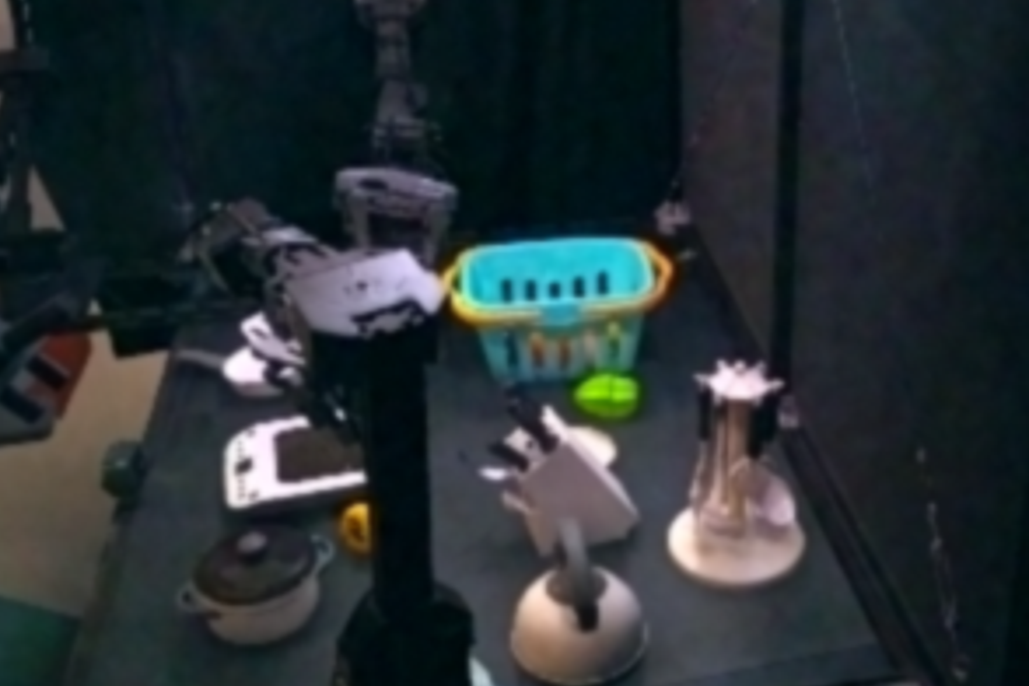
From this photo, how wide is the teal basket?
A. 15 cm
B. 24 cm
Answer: B. 24 cm
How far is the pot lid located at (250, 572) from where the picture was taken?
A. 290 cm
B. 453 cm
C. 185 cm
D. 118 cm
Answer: D. 118 cm
